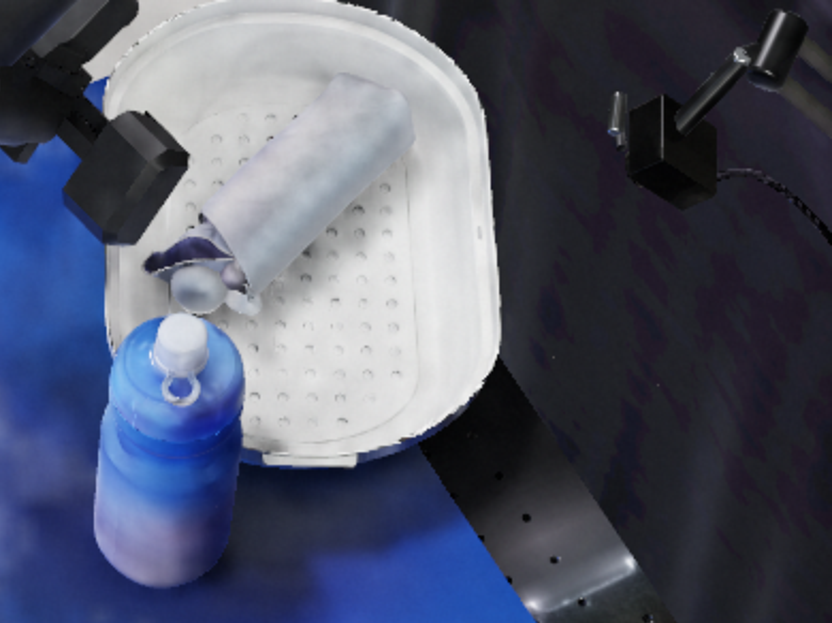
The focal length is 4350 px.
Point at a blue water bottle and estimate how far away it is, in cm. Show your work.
Pixel: (146, 487)
Opposite edges: (96, 482), (234, 502)
Apparent span = √((234 − 96)² + (502 − 482)²) = 139 px
Physical span ≈ 7.4 cm
Depth = focal length × physical span ÷ apparent span = 4350 × 7.4 ÷ 139 = 231.6 cm
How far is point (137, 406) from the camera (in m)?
2.212
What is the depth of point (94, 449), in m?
2.406
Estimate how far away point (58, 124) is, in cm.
224.2
